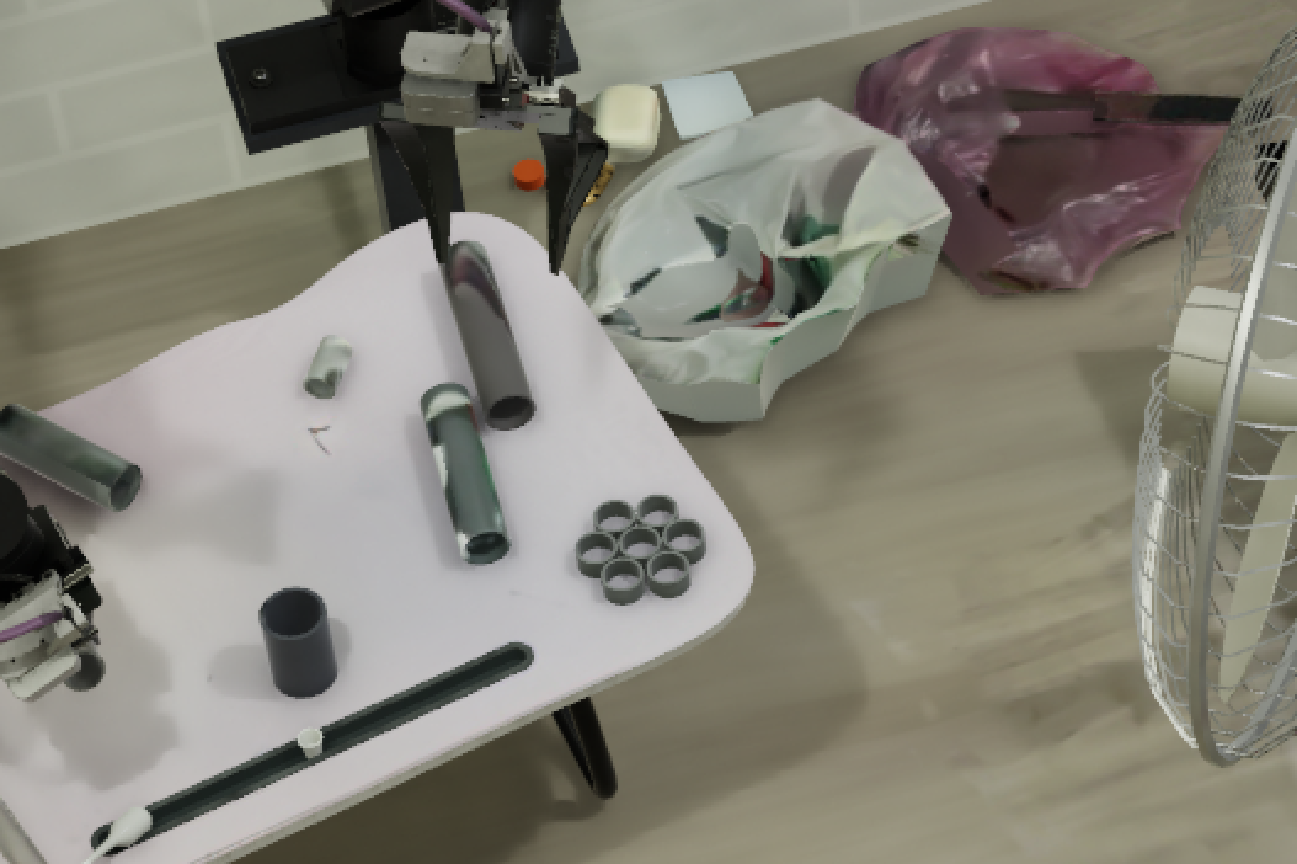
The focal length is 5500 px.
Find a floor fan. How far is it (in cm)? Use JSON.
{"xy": [1246, 331], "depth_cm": 258.6}
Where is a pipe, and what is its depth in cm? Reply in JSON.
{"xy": [104, 473], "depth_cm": 340.4}
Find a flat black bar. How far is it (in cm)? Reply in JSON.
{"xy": [1219, 109], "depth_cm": 386.6}
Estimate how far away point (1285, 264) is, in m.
2.594
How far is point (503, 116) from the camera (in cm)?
307.3
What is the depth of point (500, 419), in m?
3.437
